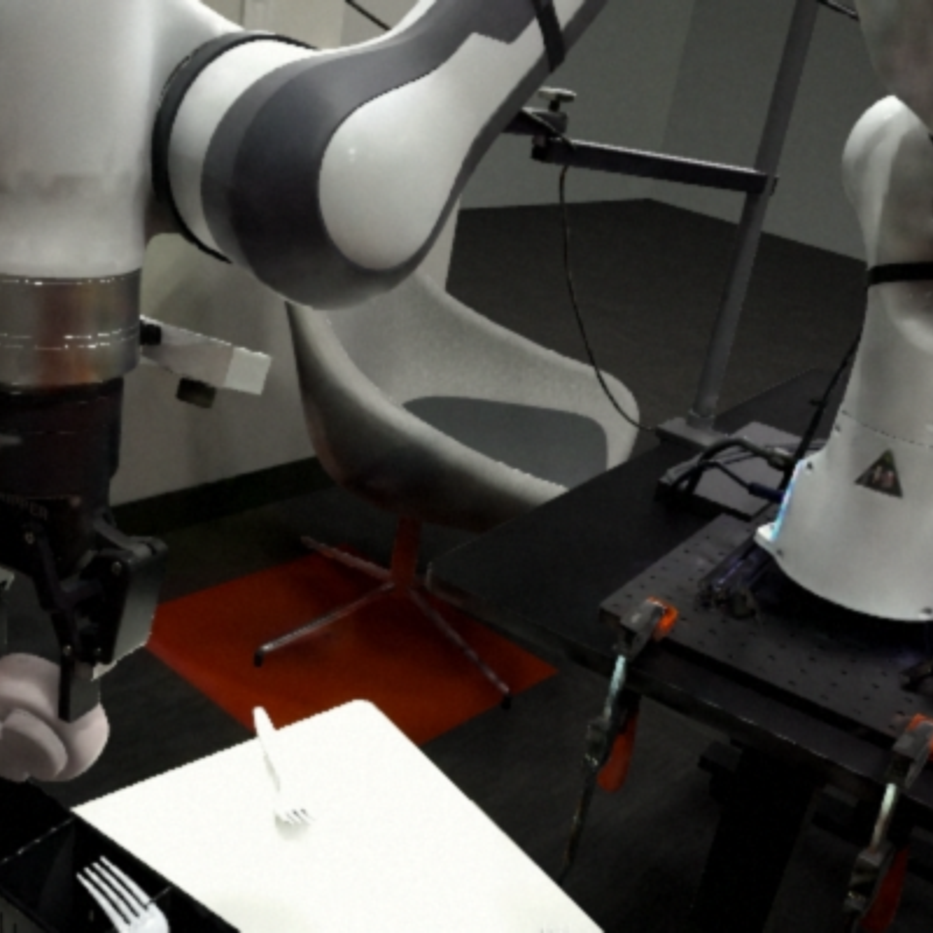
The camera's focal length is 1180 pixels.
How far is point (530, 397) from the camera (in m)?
2.43
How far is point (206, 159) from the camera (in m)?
0.47
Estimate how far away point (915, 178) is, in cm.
86.5
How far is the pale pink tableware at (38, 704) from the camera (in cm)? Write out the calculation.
Actual size ~ 6.3 cm
Opposite edges: (38, 657), (38, 778)
Apparent size = 778 - 657 = 121 px
Distance = focal length * actual size / apparent size = 1180 * 6.3 / 121 = 61.4 cm
